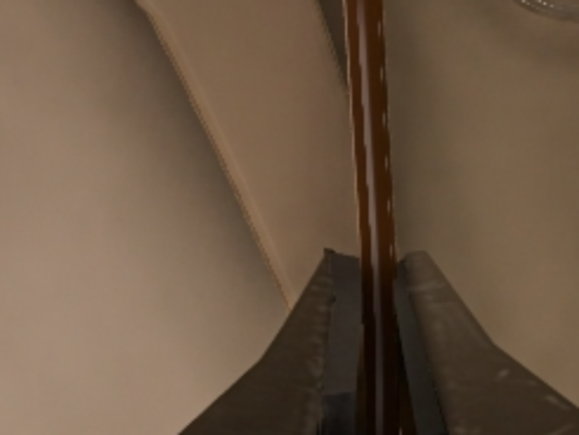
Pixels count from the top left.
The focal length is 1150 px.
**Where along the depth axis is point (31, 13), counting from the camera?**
17.2 cm

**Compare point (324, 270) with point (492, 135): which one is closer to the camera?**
point (324, 270)

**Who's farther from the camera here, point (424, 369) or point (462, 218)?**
point (462, 218)

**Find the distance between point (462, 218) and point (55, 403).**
7.3 cm

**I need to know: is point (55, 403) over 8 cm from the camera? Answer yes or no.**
yes

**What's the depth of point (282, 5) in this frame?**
16.0 cm

